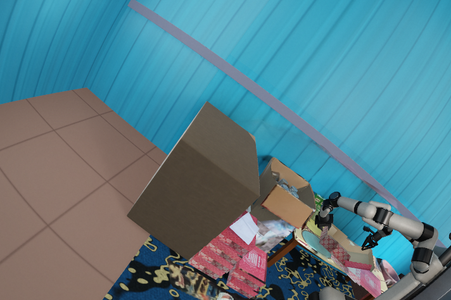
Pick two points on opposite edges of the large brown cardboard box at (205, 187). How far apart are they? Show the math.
Physical size ≈ 33.3 cm
Opposite edges: (165, 158), (242, 213)
Apparent size = √((242 - 165)² + (213 - 158)²) = 95 px
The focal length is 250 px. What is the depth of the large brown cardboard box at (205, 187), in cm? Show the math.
Depth = focal length · physical size / apparent size = 250 · 33.3 / 95 = 87.6 cm
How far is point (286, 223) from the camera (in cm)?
110.5
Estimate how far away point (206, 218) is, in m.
0.874
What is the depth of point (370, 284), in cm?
105.6
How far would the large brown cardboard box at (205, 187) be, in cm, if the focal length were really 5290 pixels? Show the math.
Depth = focal length · physical size / apparent size = 5290 · 33.3 / 95 = 1854.3 cm
